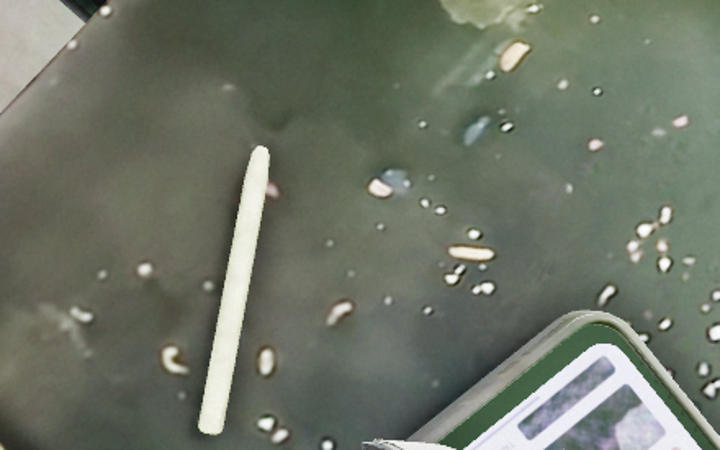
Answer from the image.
distance from camera to the thin off-white stick at (251, 229) (m)	0.157
camera range to the point at (151, 175) (m)	0.162
line length the thin off-white stick at (251, 229) to the point at (709, 270) (m)	0.118
depth reading for the point at (429, 59) (m)	0.173
